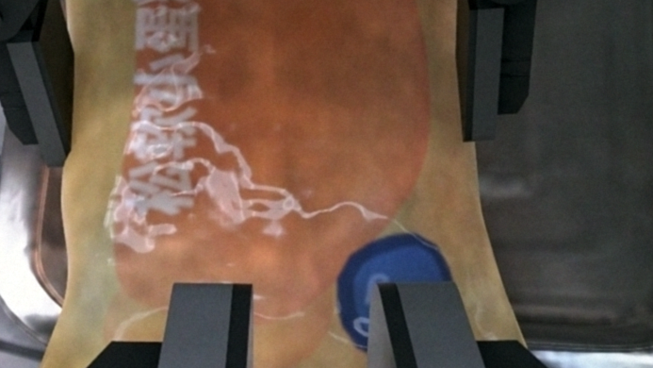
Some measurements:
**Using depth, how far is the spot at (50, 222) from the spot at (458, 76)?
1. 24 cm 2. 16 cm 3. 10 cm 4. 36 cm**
3

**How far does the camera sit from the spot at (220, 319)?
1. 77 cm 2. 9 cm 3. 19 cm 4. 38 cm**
2

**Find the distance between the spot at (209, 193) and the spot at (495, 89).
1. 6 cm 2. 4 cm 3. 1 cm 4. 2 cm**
1

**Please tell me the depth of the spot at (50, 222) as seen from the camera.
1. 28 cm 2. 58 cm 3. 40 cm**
1

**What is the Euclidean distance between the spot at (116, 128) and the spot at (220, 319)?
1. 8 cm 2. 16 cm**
2

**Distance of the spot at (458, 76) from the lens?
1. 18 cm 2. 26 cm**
2

